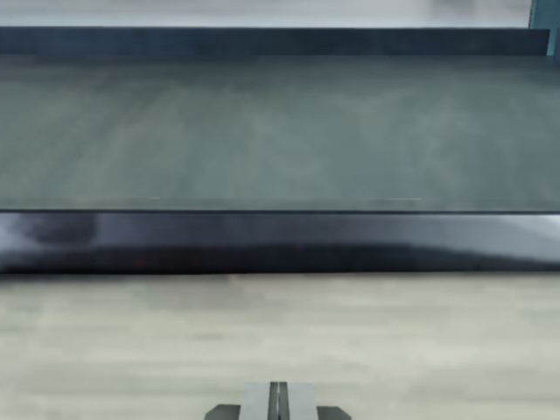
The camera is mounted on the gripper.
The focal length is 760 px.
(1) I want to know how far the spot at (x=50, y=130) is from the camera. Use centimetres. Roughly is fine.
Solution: 36 cm.
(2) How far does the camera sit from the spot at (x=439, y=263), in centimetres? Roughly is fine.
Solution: 24 cm.
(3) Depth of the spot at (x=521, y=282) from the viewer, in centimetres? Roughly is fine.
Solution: 24 cm.
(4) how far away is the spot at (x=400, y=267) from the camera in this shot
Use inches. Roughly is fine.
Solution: 10 in.
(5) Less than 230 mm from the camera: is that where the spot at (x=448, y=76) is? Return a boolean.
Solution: False
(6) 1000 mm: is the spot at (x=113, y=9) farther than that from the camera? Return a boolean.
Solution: False
